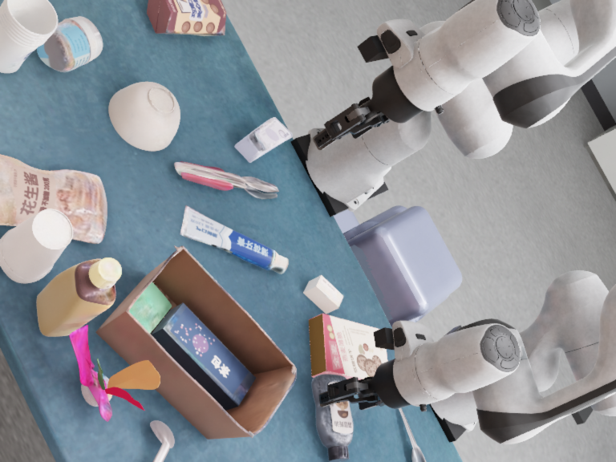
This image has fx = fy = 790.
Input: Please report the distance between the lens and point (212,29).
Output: 149.3 centimetres
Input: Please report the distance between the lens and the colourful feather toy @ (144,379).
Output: 102.0 centimetres
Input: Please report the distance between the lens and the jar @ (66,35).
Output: 119.9 centimetres
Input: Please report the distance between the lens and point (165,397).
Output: 114.9 centimetres
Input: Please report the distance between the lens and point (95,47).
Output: 124.4 centimetres
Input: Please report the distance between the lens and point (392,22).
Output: 104.5 centimetres
